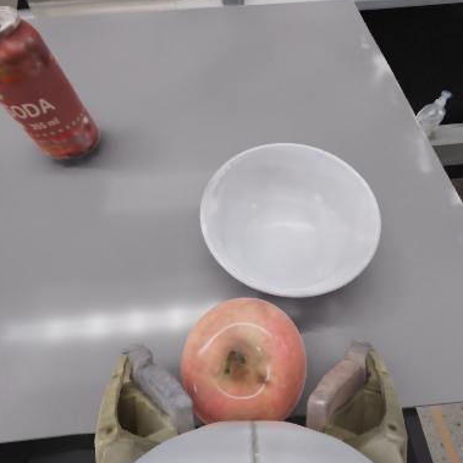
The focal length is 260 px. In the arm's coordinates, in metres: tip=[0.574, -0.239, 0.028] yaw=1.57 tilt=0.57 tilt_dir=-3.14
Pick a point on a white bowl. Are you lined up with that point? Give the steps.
White bowl: pixel (269, 214)
Spot straight below the gripper: (248, 350)
Offset right in the picture ≈ 0.022 m
Offset up in the picture ≈ 0.120 m
Picture right, in the arm's axes = (cos(yaw), sin(yaw)) = (cos(1.57), sin(1.57)) = (0.001, 1.000)
Picture up, in the arm's axes = (-sin(yaw), cos(yaw)) = (-1.000, 0.001)
Move = offset right * picture right + offset up * picture up = 0.022 * (0.001, 1.000) + 0.120 * (-1.000, 0.001) = (-0.120, 0.022) m
New position = tip + move = (0.574, -0.239) + (-0.120, 0.022) = (0.454, -0.217) m
Distance to move = sqrt((-0.120)^2 + 0.022^2) = 0.122 m
Lined up (within 0.02 m)? 0.122 >= 0.02, so no
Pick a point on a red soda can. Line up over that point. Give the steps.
Red soda can: pixel (4, 38)
Spot straight below the gripper: (248, 350)
Offset right in the picture ≈ -0.185 m
Offset up in the picture ≈ 0.214 m
Picture right, in the arm's axes = (cos(yaw), sin(yaw)) = (cos(1.57), sin(1.57)) = (0.001, 1.000)
Picture up, in the arm's axes = (-sin(yaw), cos(yaw)) = (-1.000, 0.001)
Move = offset right * picture right + offset up * picture up = -0.185 * (0.001, 1.000) + 0.214 * (-1.000, 0.001) = (-0.214, -0.185) m
New position = tip + move = (0.574, -0.239) + (-0.214, -0.185) = (0.360, -0.424) m
Distance to move = sqrt((-0.214)^2 + (-0.185)^2) = 0.283 m
Lined up before moving (within 0.02 m)? 0.283 >= 0.02, so no
